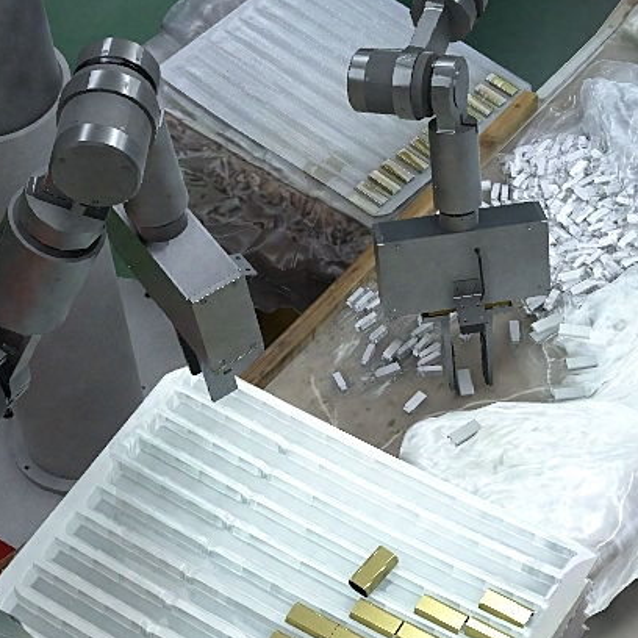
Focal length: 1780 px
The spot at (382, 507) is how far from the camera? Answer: I'd say 5 feet.
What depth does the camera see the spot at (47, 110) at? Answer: Around 6 feet.
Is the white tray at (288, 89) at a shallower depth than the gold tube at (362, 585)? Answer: no
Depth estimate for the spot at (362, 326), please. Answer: Close to 6 feet.
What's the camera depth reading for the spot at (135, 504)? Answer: Depth: 5 feet.
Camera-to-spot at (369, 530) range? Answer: Roughly 5 feet from the viewpoint.
